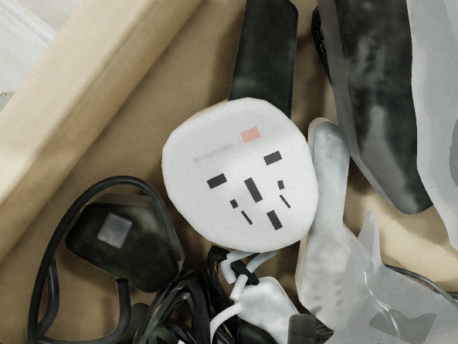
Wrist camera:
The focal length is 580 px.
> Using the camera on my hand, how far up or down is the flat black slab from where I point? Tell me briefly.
3.8 inches up.
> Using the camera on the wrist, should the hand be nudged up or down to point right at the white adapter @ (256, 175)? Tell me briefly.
Up, toward the white adapter @ (256, 175).
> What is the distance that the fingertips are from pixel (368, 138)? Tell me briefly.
About 2.7 inches.
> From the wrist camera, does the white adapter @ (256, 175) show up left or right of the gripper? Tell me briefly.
I'm going with left.
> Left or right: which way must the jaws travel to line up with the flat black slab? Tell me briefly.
Confirmed: left.
